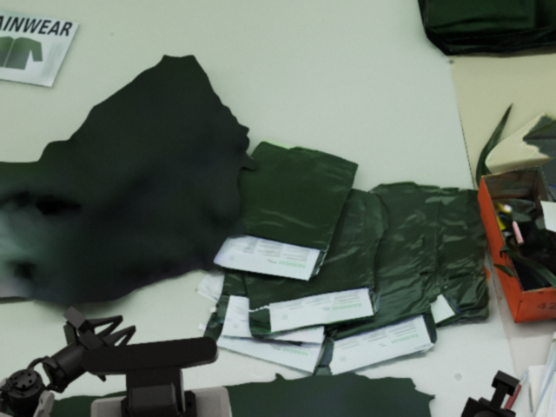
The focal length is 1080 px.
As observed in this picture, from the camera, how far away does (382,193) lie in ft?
7.931

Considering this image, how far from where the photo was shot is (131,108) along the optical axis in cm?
248.9

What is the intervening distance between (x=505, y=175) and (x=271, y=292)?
55.9 cm

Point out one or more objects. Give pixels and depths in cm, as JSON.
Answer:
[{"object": "dark green strap", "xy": [499, 128], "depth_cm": 252.6}, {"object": "dark green pouch", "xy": [295, 215], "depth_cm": 238.4}, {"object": "dark rain jacket", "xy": [170, 166], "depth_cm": 241.7}]

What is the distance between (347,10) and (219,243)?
792 millimetres

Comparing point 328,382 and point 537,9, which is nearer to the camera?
point 328,382

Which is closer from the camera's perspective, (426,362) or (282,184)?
(426,362)

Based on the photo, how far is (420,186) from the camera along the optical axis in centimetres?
242.3

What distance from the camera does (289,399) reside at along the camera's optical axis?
2.140m

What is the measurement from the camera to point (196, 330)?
225.4cm

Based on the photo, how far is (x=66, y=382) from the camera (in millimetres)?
1844

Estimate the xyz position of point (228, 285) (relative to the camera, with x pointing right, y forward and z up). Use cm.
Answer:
(-10.6, 230.4, -16.3)

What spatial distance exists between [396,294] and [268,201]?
1.209 ft

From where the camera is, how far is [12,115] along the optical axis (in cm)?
262.4

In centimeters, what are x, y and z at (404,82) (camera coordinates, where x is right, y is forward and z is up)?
(30.7, 263.2, 30.7)

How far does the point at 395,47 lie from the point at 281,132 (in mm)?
389

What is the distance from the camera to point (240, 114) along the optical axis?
259.5cm

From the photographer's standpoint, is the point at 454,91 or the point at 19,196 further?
the point at 454,91
